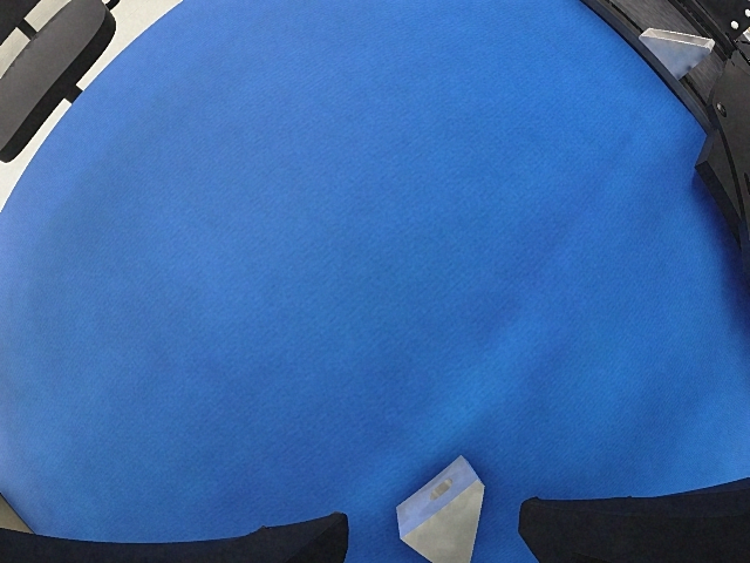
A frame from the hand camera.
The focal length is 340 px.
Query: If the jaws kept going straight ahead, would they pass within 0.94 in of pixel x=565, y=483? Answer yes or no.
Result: No
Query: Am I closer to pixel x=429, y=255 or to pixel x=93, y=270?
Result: Pixel x=429, y=255
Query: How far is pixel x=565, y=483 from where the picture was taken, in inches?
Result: Approximately 3.8 in
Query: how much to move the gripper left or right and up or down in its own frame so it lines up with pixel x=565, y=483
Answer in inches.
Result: 2.1 in to the right, 0.4 in down
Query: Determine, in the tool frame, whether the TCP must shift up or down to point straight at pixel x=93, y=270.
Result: Up
